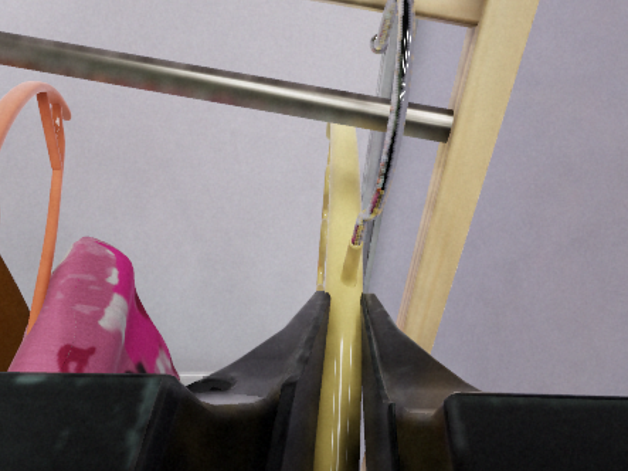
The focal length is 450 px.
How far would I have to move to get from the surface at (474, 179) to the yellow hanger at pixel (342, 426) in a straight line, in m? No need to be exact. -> 0.08 m
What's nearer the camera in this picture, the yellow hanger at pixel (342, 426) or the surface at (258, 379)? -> the surface at (258, 379)
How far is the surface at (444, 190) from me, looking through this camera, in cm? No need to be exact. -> 13 cm
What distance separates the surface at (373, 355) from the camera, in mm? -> 93 mm
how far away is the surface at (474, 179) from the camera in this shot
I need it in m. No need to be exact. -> 0.13 m
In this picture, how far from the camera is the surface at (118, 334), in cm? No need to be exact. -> 30 cm
